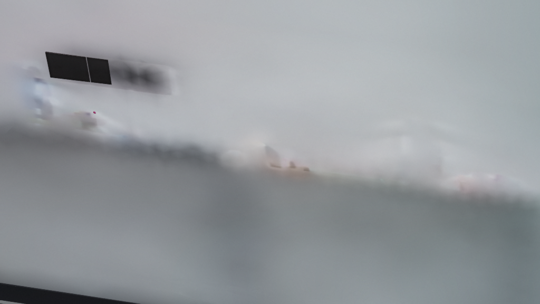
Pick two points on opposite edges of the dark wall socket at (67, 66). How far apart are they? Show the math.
Actual span ≈ 8.7 cm
Edge pixels: (47, 64), (88, 69)
Apparent span = √((88 - 47)² + (69 - 64)²) = 41 px
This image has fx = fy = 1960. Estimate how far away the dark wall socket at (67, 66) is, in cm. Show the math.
Distance = focal length × actual span / apparent span = 1960 × 8.7 / 41 = 415.9 cm
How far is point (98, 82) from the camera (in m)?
4.094
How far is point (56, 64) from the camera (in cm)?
407.0
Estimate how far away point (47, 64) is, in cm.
407.8
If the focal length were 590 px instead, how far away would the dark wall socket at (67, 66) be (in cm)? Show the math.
Distance = focal length × actual span / apparent span = 590 × 8.7 / 41 = 125.2 cm
